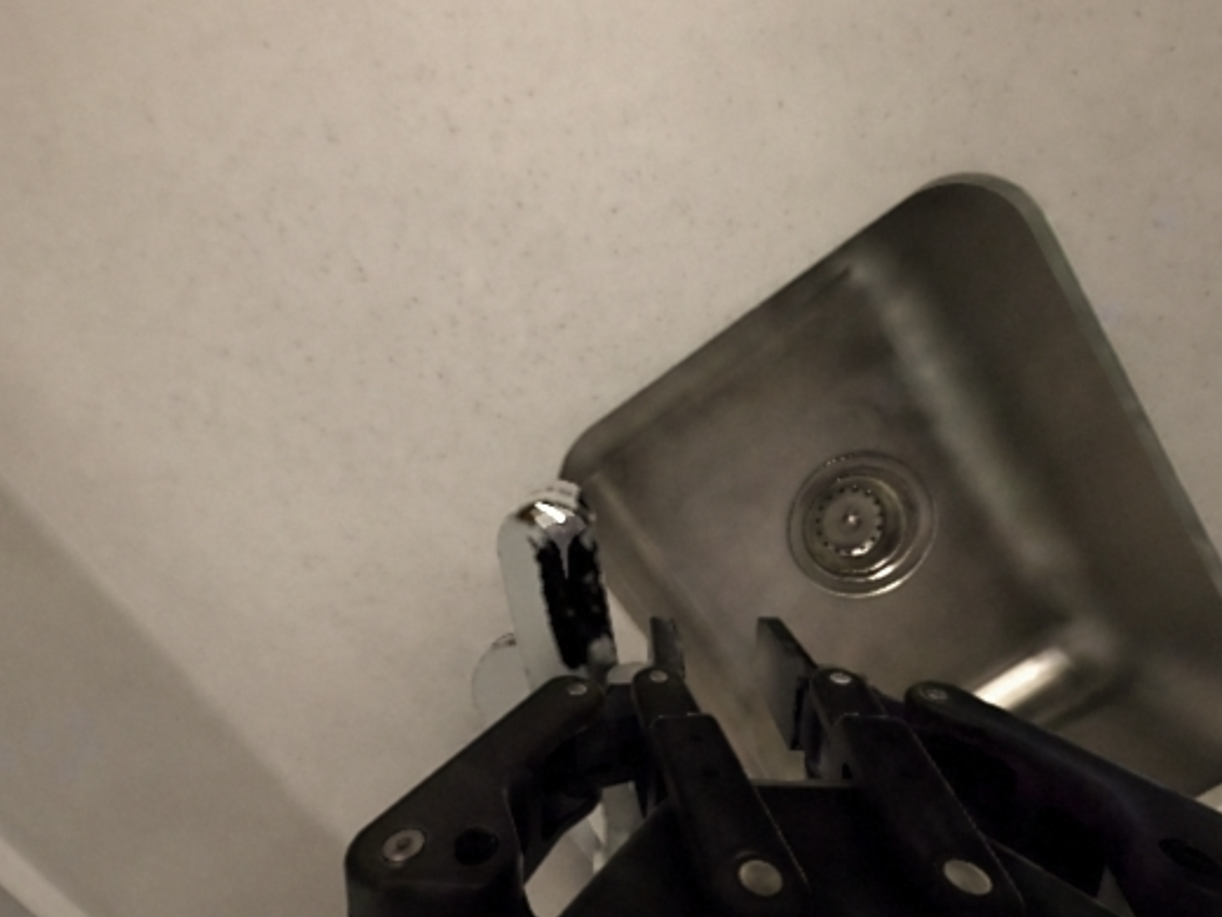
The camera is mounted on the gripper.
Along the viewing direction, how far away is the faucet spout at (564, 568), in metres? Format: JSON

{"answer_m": 0.127}

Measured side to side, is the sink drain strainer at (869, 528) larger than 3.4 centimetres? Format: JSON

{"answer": true}

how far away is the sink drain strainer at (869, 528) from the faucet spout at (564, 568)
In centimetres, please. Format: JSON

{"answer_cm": 39.4}

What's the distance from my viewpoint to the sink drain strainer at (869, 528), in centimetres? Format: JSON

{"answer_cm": 45.4}

